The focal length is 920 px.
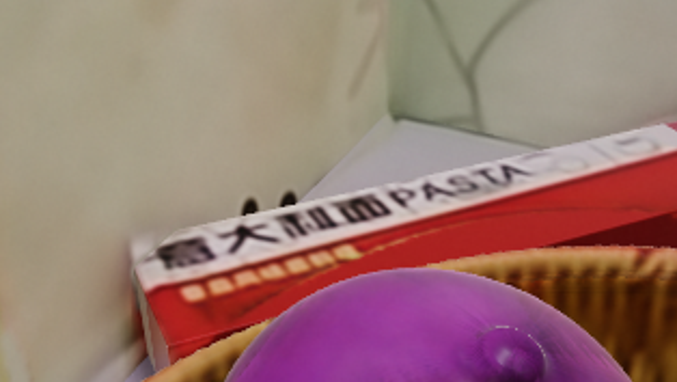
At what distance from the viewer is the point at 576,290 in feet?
0.762

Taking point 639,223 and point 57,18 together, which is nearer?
point 57,18

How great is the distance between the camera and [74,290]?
28.7cm

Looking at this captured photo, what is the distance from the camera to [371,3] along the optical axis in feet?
1.442

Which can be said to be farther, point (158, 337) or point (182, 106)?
point (182, 106)

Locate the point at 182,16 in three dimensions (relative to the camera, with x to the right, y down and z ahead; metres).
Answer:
(-0.054, -0.061, 0.327)

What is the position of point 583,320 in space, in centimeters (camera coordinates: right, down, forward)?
(6.3, 3.4, 23.5)

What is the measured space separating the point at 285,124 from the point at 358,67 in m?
0.069

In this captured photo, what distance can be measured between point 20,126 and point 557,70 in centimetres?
28.5

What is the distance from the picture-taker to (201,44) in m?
0.339

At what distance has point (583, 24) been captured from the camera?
44.8 cm

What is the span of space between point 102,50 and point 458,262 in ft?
0.453

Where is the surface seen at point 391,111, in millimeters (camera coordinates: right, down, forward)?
(30, -44, 514)

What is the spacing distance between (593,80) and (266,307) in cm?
23.7

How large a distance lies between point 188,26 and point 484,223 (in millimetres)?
127

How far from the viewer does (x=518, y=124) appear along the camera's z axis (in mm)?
485

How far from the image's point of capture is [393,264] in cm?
31.5

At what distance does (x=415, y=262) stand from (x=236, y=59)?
109 millimetres

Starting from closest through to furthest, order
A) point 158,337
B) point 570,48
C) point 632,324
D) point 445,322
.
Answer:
point 445,322, point 632,324, point 158,337, point 570,48

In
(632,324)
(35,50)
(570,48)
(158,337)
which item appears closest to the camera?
(632,324)

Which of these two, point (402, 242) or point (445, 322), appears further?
point (402, 242)

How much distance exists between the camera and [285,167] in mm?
407

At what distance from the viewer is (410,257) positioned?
0.318m
